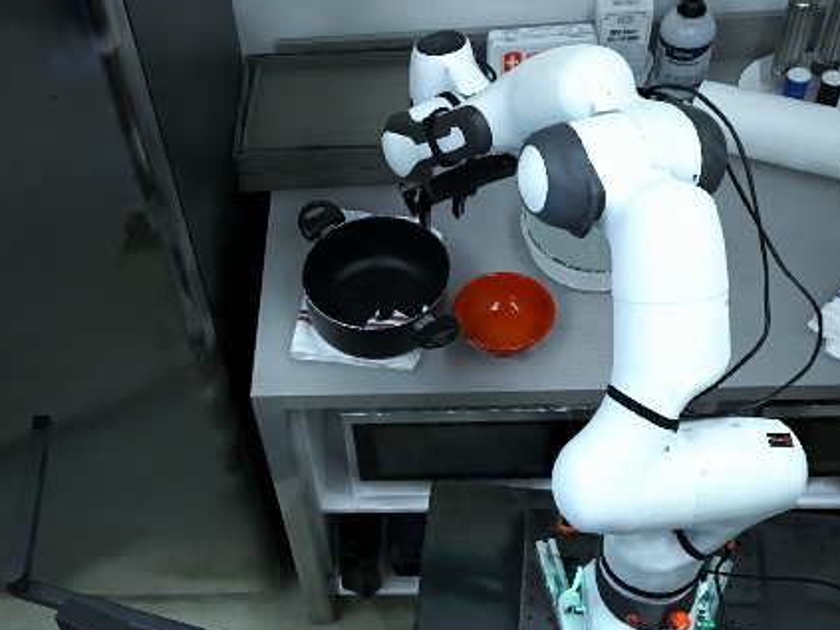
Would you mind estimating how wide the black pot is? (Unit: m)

Around 0.25 meters, I'd say.

